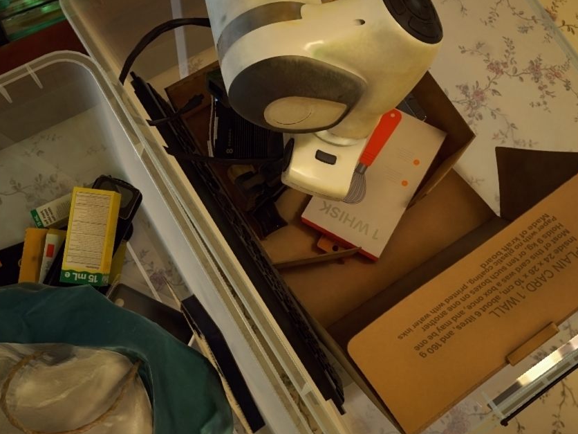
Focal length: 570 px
Please report the distance between the lens and the point at (259, 1). Tell me briefly.
Roughly 431 mm.
is the point at (512, 169) behind the point at (350, 79) depth-wise
(Y/N)
Y
For this image, determine the depth of the point at (576, 183). Tell me briefly.
499 mm or so.
